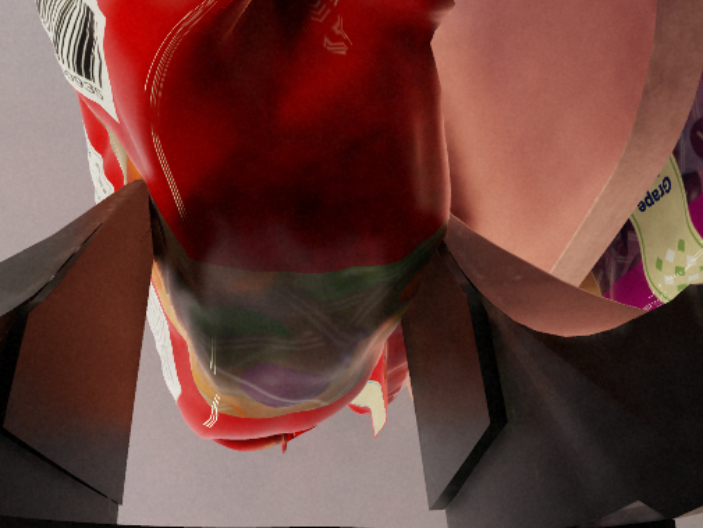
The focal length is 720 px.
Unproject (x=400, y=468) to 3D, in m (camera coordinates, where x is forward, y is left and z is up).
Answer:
(0.527, -0.037, -0.154)

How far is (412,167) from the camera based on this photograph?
8.8cm

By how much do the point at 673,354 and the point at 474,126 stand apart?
221 mm

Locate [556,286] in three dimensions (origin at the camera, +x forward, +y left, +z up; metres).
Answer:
(0.090, -0.026, -0.003)

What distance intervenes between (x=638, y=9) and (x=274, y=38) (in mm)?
94

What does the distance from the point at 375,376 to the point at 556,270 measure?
120 millimetres

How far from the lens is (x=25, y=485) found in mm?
82

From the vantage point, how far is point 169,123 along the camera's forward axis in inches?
3.11

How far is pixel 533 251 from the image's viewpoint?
21.7 cm

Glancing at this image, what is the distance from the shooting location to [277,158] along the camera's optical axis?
3.31 inches

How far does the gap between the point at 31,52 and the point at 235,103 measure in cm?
53.0

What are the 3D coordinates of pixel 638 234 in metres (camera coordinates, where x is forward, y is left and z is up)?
(0.370, -0.156, 0.013)

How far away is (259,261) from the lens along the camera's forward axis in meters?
0.098

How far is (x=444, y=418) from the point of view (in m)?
0.109

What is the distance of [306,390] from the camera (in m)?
0.135

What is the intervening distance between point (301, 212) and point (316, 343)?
0.114ft

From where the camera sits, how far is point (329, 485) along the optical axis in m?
0.520
